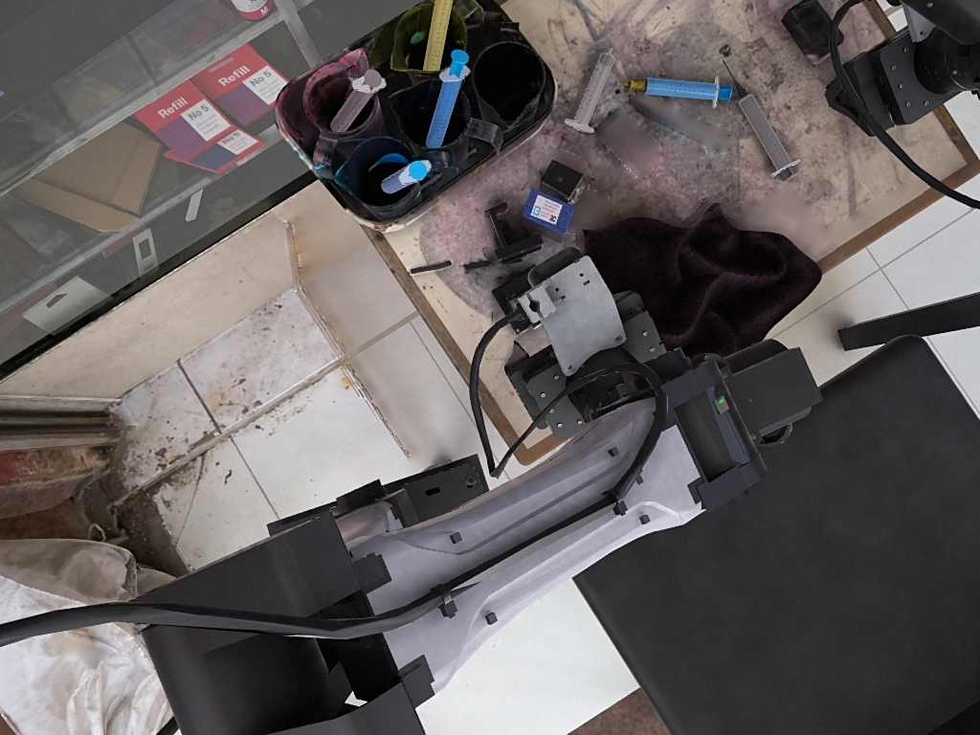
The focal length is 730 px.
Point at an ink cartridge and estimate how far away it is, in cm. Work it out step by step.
Pixel: (542, 213)
Endpoints: (525, 205), (568, 225)
Apparent span = sqrt((568 - 525)^2 + (225 - 205)^2) = 47 px
Actual span: about 4.3 cm
Depth = focal length * actual span / apparent span = 730 * 4.3 / 47 = 66.8 cm
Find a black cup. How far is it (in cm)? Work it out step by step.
Pixel: (508, 73)
Endpoints: (473, 89), (544, 69)
Apparent span = sqrt((544 - 473)^2 + (89 - 69)^2) = 74 px
Actual span: about 6.4 cm
Depth = focal length * actual span / apparent span = 730 * 6.4 / 74 = 63.1 cm
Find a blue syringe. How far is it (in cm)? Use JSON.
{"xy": [443, 112], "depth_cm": 64.7}
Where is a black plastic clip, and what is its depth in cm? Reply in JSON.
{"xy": [531, 247], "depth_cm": 69.4}
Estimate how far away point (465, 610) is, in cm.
27.9
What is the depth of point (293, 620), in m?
0.229
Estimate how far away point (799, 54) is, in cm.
71.7
